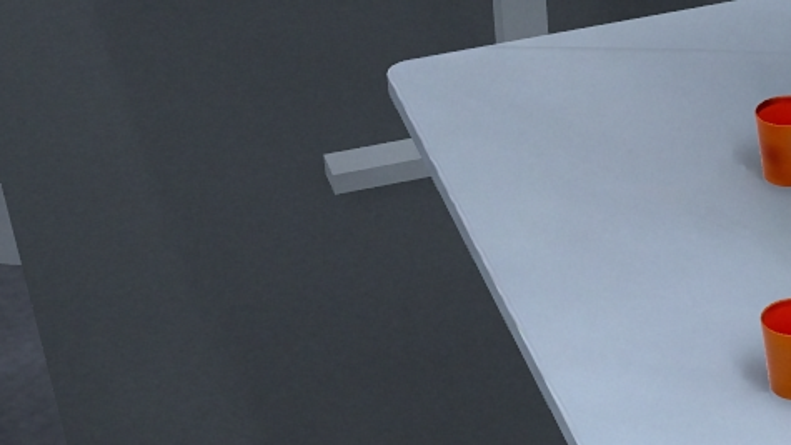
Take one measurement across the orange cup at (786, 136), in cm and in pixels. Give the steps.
Real size ≈ 9.8 cm
Edges: (786, 95), (786, 186)
Apparent size = 186 - 95 = 91 px
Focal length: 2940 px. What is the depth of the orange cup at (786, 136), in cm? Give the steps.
Depth = focal length * real size / apparent size = 2940 * 9.8 / 91 = 316.6 cm
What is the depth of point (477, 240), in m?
3.070
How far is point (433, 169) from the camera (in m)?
3.214
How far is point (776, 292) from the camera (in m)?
2.947
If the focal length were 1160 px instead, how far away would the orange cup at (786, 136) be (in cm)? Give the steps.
Depth = focal length * real size / apparent size = 1160 * 9.8 / 91 = 124.9 cm
